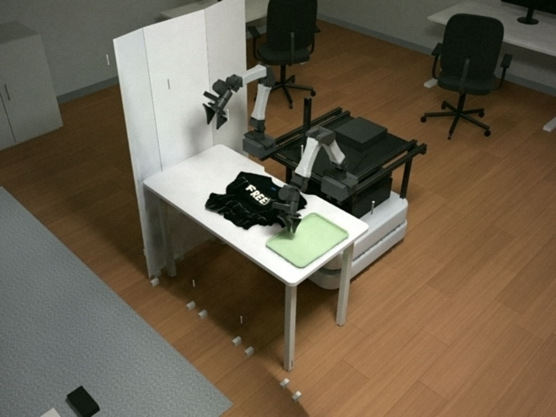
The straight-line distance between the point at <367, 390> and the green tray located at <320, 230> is 90 centimeters.
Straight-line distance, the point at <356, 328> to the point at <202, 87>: 168 centimeters.
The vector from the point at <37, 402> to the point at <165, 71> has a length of 186 centimeters.
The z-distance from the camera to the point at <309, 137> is 266 centimeters.
